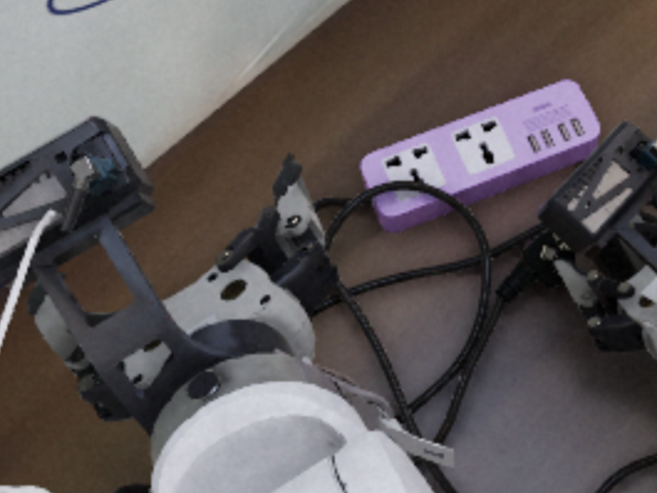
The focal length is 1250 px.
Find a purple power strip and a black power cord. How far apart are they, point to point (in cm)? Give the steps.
Purple power strip: at (459, 162), depth ≈ 83.2 cm
Black power cord: at (348, 206), depth ≈ 79.7 cm
Offset across the image ≈ 7.5 cm
Depth offset = 83.2 − 79.7 = 3.5 cm
Total distance = √(offset across the image² + depth offset²) = √(7.5² + 3.5²) = 8.3 cm
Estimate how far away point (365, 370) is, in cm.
80.8
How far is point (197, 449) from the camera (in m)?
0.439
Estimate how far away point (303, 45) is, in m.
0.900
